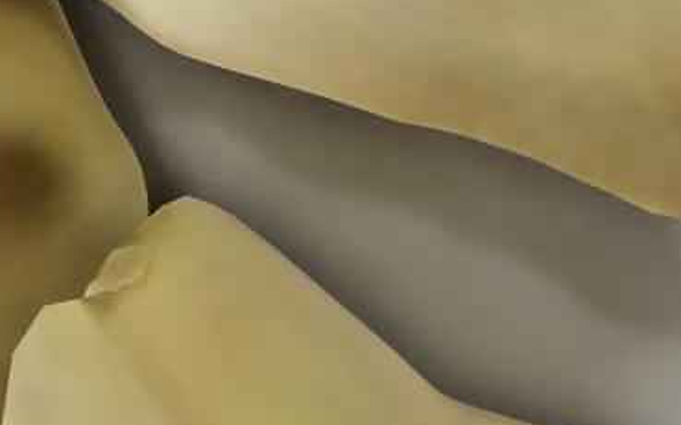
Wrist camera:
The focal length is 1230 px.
**Question:** Tell me how far into the scene the spot at pixel 107,198 sits, measured from the camera. Report lengths in cm. Return JSON.
**Answer:** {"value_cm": 9.3}

**Question:** depth of the spot at pixel 28,235
Report lengths in cm. Return JSON.
**Answer:** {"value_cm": 9.2}

**Question:** Please tell me the depth of the spot at pixel 364,30 as seen from the camera. Report lengths in cm. Return JSON.
**Answer:** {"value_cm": 7.7}

**Question:** How far does the camera sit from the spot at pixel 523,56 in cm? Return JSON.
**Answer:** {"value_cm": 7.0}

**Question:** Along the viewing direction, how far away is the spot at pixel 643,124 in cm? Return JSON.
**Answer:** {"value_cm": 7.0}

